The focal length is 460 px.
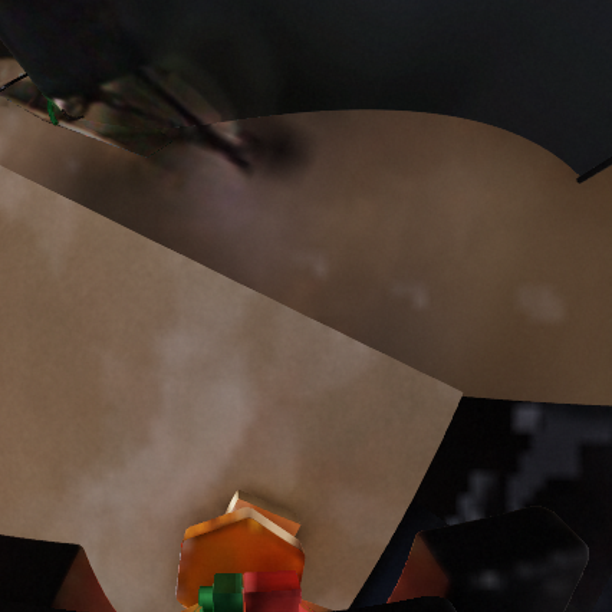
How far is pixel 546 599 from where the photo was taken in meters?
0.044

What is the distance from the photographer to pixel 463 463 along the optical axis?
0.464 meters

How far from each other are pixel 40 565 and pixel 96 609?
12 millimetres

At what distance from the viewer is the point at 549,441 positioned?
347 mm

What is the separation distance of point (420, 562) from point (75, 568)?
39 mm

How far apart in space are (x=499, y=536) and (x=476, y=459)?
447 mm

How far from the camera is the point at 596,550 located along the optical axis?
234 millimetres

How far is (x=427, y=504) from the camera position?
0.484m

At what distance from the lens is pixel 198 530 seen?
16.0cm

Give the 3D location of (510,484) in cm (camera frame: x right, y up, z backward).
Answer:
(18.5, -15.9, -36.6)

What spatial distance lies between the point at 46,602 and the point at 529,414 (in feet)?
1.437

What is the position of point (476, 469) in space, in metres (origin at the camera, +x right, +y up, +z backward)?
(0.176, -0.166, -0.434)

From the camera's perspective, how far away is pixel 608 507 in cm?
24.6

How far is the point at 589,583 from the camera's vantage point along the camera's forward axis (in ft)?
0.729

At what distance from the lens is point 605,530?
0.237 meters

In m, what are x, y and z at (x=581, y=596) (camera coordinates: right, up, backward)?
(0.181, -0.186, -0.222)

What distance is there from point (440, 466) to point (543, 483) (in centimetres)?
19.1
